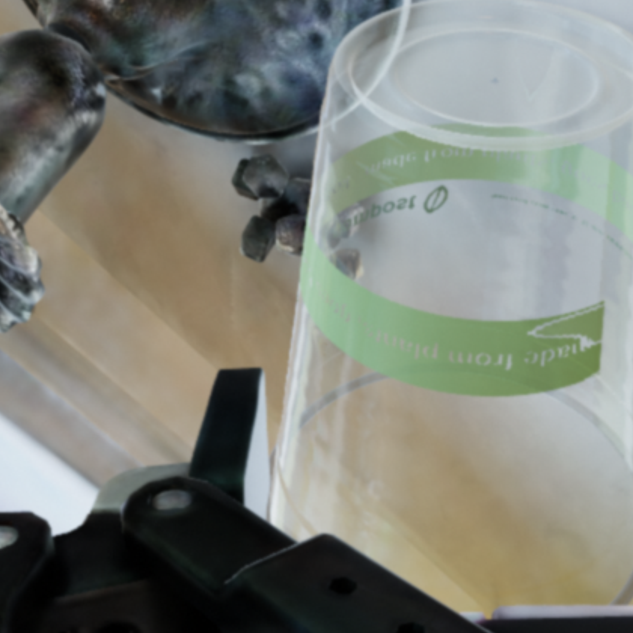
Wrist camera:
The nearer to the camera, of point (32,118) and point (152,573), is point (152,573).
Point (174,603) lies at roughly 11.3 cm from the camera.
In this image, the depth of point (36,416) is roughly 24.1 cm.
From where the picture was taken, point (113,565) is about 11.2 cm away.
